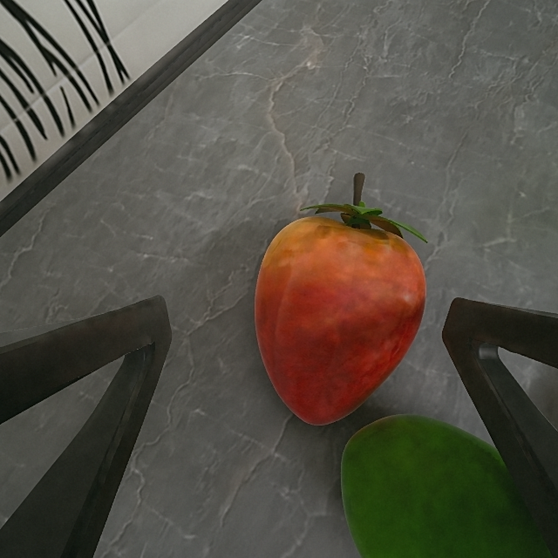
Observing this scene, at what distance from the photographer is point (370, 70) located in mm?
168

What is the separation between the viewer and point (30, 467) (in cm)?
12.1

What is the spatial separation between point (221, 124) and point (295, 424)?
159mm

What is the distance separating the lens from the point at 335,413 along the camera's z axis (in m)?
0.102

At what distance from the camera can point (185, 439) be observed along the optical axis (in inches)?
4.73

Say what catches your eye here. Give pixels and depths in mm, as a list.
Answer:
- red strawberry (352,278): 82 mm

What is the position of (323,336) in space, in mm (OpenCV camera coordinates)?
(13, 17, 85)

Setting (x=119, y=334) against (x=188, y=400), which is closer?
(x=119, y=334)

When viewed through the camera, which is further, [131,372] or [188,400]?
[188,400]

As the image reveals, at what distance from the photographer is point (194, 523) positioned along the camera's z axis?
112 millimetres

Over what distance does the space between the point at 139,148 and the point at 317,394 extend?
159 millimetres

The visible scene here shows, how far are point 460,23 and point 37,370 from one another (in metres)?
0.258

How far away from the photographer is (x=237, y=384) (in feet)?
0.410

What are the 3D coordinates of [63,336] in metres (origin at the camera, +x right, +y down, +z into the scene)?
(-0.036, 0.009, 0.048)

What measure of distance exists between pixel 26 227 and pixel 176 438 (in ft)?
0.441

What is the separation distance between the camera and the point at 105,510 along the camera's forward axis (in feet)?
0.204

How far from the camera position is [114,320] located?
0.062m

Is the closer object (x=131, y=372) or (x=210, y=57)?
(x=131, y=372)
